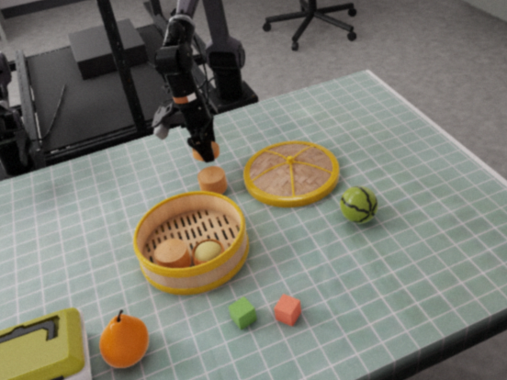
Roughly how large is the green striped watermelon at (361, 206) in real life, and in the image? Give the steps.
Actual size: about 7.5 cm
Edges: (345, 190), (372, 217)
Apparent size = sqrt((372 - 345)^2 + (217 - 190)^2) = 38 px
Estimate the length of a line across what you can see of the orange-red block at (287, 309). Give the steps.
Actual size: about 4.6 cm
Edges: (282, 322), (292, 297)
Apparent size = sqrt((292 - 282)^2 + (322 - 297)^2) = 27 px
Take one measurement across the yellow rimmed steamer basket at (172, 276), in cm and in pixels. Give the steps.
Actual size: about 20.7 cm
Edges: (139, 260), (245, 225)
Apparent size = sqrt((245 - 139)^2 + (260 - 225)^2) = 112 px
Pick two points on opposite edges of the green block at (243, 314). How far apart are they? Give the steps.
Actual size: about 4.6 cm
Edges: (235, 302), (249, 323)
Apparent size = sqrt((249 - 235)^2 + (323 - 302)^2) = 25 px
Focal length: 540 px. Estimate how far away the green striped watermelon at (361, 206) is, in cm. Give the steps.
Depth = focal length * actual size / apparent size = 540 * 7.5 / 38 = 106.6 cm
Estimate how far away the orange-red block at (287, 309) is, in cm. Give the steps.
Depth = focal length * actual size / apparent size = 540 * 4.6 / 27 = 92.0 cm
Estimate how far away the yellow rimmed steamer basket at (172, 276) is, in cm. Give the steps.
Depth = focal length * actual size / apparent size = 540 * 20.7 / 112 = 99.8 cm
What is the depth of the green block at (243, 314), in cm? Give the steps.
Depth = focal length * actual size / apparent size = 540 * 4.6 / 25 = 99.4 cm
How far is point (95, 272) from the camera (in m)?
1.08
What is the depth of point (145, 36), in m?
2.06
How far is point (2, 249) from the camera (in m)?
1.15
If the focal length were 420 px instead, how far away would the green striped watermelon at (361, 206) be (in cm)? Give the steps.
Depth = focal length * actual size / apparent size = 420 * 7.5 / 38 = 82.9 cm
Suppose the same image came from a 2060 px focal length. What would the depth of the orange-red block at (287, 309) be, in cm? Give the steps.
Depth = focal length * actual size / apparent size = 2060 * 4.6 / 27 = 351.0 cm
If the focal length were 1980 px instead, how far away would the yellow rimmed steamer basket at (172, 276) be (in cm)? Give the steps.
Depth = focal length * actual size / apparent size = 1980 * 20.7 / 112 = 365.9 cm
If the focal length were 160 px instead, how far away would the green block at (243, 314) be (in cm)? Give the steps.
Depth = focal length * actual size / apparent size = 160 * 4.6 / 25 = 29.4 cm
